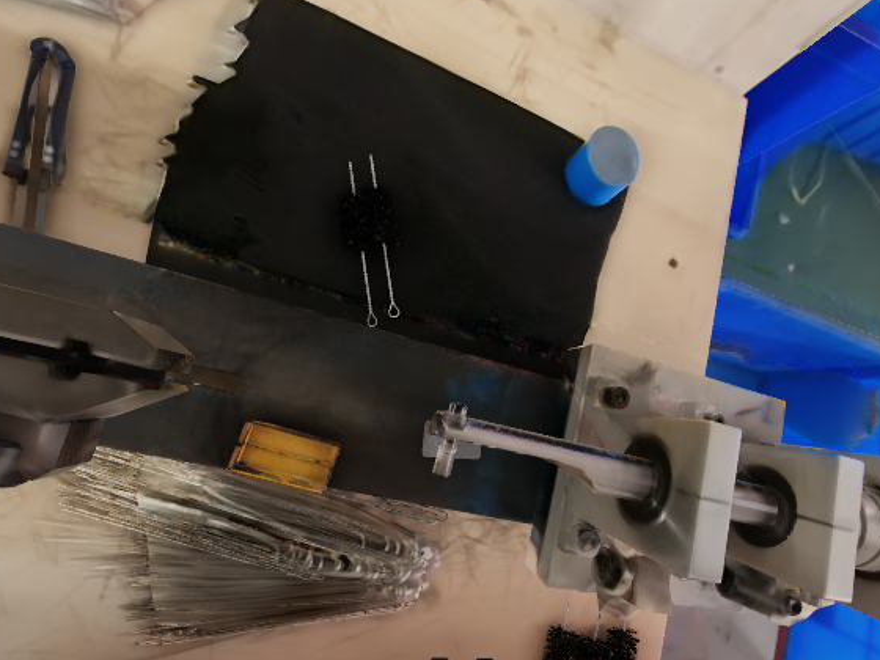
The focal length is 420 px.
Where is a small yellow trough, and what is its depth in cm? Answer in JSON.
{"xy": [308, 453], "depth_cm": 24.8}
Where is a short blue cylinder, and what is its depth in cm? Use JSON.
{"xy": [590, 184], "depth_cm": 33.8}
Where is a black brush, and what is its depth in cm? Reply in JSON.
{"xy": [593, 648], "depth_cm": 32.5}
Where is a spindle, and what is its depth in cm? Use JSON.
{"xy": [641, 472], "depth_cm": 18.2}
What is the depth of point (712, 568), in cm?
15.9
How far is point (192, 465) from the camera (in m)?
0.263
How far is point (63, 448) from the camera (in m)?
0.127
